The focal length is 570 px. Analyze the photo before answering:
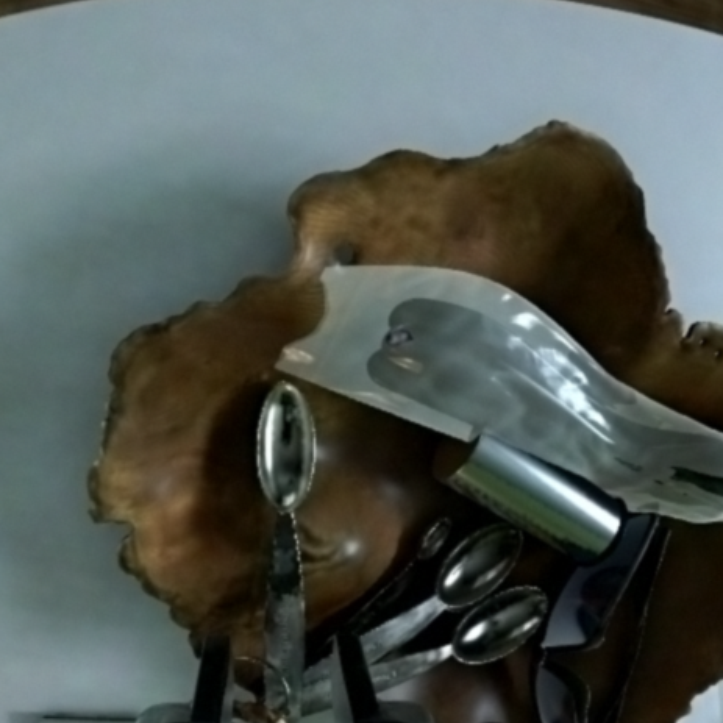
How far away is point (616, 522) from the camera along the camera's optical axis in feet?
0.683

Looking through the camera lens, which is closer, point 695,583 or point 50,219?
point 50,219

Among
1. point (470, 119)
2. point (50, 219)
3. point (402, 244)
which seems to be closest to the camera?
point (402, 244)

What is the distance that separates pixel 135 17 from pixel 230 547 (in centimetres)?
20.9

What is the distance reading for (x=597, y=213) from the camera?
18.5 cm

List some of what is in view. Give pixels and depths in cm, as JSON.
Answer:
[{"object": "shiny metal cylinder", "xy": [495, 466], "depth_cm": 19.3}, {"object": "measuring spoons", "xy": [517, 616], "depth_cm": 23.5}]

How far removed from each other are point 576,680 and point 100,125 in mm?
299

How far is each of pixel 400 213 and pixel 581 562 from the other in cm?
15.7

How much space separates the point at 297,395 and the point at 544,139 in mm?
116

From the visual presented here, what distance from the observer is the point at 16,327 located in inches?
7.87

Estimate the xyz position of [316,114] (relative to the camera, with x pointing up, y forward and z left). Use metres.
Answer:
(0.096, 0.209, 0.015)

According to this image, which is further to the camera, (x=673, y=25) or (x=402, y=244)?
(x=673, y=25)

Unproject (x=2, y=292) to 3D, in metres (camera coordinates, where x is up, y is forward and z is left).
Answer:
(0.028, 0.197, 0.143)

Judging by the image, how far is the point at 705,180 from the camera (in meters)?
0.240

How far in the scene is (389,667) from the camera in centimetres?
19.9

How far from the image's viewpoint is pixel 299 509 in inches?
7.47

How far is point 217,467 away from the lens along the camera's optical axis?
0.190m

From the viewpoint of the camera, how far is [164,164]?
202mm
